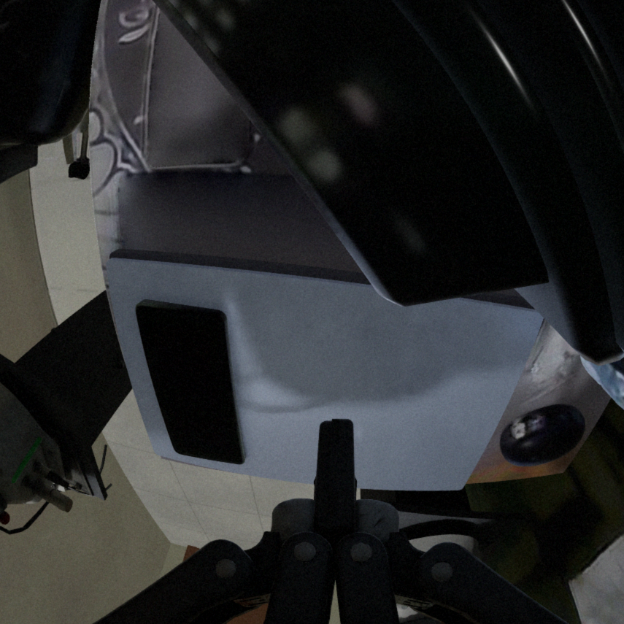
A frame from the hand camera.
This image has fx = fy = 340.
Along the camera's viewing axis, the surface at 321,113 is 8 cm out.
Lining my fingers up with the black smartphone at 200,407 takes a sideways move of 12 cm to the left.
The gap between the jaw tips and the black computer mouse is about 25 cm.
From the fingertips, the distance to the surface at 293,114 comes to 10 cm.
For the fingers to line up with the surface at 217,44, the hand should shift 4 cm to the left.
